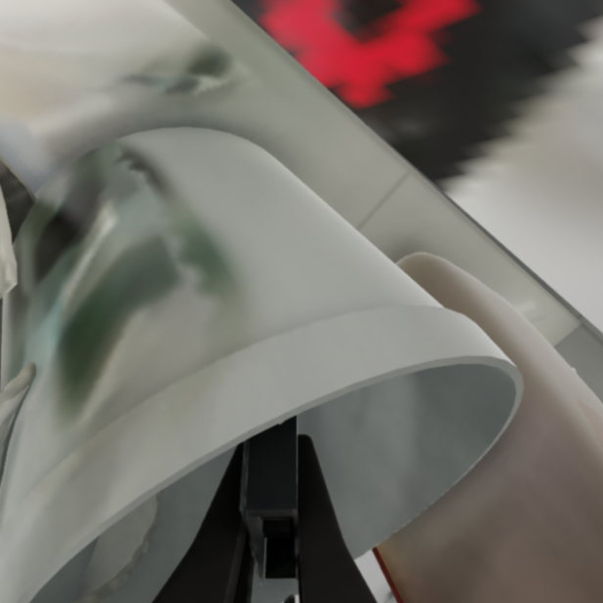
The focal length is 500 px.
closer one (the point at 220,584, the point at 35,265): the point at 220,584
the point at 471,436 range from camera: 132 millimeters
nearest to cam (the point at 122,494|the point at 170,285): the point at 122,494
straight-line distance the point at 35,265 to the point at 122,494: 63 millimeters
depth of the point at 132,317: 80 millimeters
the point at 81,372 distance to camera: 78 millimeters
